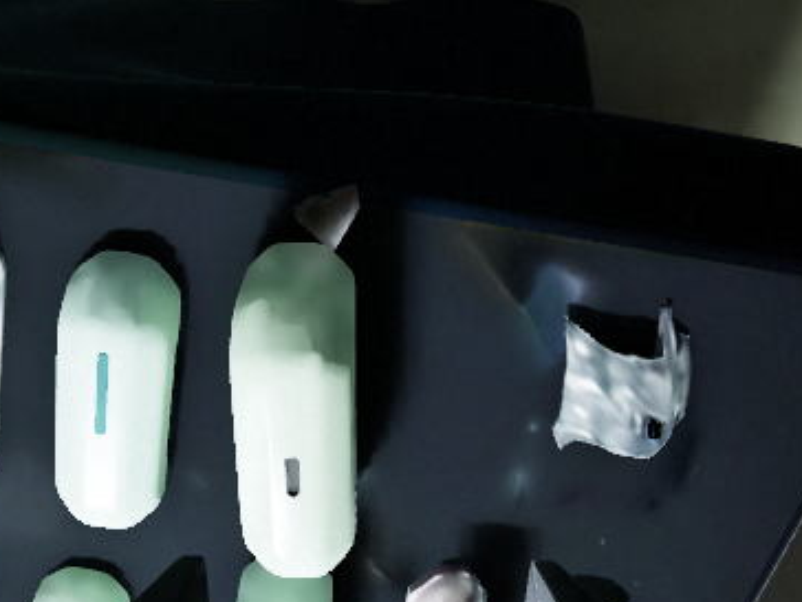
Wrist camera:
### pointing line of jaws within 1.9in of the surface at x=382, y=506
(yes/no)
Yes

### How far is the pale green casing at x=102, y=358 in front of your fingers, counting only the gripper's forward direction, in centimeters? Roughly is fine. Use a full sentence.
The remaining forward travel before the fingers are even with the pale green casing at x=102, y=358 is 4cm.

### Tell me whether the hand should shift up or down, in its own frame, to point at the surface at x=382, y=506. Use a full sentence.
In the tool frame, the vertical direction toward the surface at x=382, y=506 is down.

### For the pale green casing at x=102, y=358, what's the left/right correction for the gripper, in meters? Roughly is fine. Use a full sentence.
The lateral move that lines the hand up with the pale green casing at x=102, y=358 is 0.05m left.

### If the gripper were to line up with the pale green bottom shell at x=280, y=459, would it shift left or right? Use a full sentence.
To line up with the pale green bottom shell at x=280, y=459, the gripper must shift left.

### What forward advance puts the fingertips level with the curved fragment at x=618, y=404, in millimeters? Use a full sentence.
Along the tool axis, the curved fragment at x=618, y=404 sits beyond the tool tip by 51mm.

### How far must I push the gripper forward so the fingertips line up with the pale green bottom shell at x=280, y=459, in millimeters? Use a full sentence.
In the gripper's forward direction, the gap from the tips to the pale green bottom shell at x=280, y=459 measures 28mm.

